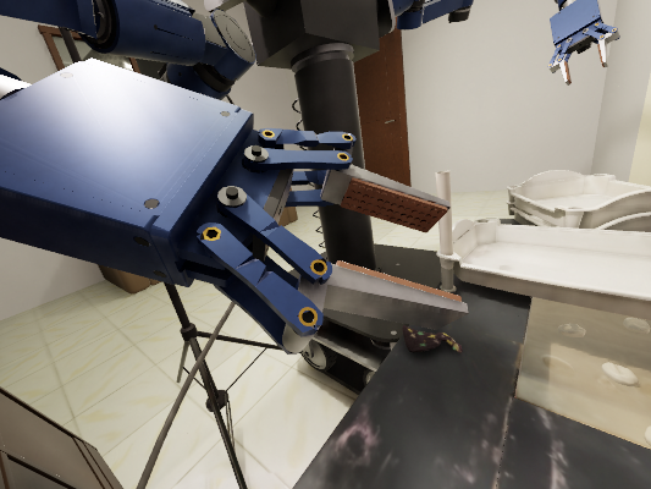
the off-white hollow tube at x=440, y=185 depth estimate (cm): 53.7
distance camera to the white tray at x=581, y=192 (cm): 92.2
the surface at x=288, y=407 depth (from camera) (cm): 87.0
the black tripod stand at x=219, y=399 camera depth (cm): 77.8
